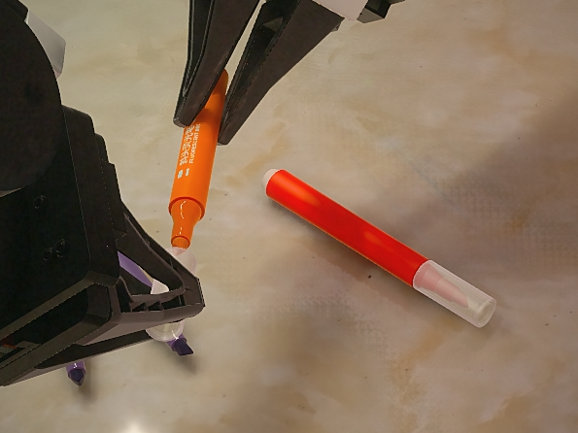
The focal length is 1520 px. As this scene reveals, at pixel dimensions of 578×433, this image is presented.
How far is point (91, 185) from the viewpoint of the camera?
488mm

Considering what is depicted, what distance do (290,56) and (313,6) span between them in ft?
0.077

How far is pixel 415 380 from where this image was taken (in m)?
0.661

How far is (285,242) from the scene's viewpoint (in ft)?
2.385

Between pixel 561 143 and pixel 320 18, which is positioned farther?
pixel 561 143

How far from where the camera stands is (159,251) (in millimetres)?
566

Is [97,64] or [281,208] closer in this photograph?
[281,208]

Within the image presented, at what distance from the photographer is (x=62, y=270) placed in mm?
477

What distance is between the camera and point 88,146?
0.496 metres

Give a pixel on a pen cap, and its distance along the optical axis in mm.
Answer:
[464, 304], 679 mm

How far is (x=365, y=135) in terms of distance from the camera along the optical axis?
79.2cm

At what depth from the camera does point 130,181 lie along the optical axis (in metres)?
0.759

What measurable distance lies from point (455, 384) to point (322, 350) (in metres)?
0.060

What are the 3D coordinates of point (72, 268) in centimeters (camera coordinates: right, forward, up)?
(-6.7, 47.5, -1.6)

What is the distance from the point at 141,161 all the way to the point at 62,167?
283 millimetres

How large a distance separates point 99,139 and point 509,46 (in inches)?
15.47

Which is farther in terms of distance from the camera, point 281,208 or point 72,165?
point 281,208

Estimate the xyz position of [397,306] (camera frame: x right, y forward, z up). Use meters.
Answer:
(0.050, 0.695, -0.041)
